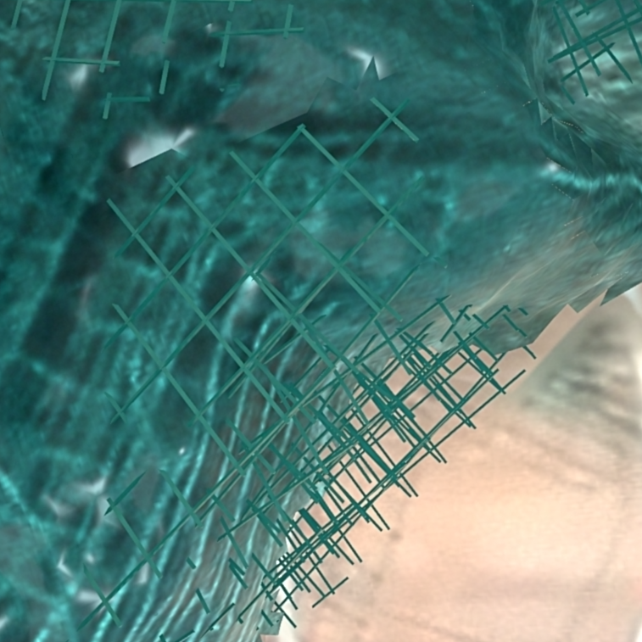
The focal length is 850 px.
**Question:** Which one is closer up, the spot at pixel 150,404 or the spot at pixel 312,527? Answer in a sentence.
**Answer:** Pretty sure it's the spot at pixel 150,404.

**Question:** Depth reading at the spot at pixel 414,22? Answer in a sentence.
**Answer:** I'd estimate 16.0 cm.

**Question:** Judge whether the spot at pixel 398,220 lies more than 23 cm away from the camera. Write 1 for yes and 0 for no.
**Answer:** 0

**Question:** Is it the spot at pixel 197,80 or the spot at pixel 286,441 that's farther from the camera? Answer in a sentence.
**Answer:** That would be the spot at pixel 286,441.

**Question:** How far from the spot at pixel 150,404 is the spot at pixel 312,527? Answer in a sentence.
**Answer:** That's roughly 7.2 cm.

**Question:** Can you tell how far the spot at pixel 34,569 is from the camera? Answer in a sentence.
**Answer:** That's 16.2 cm.

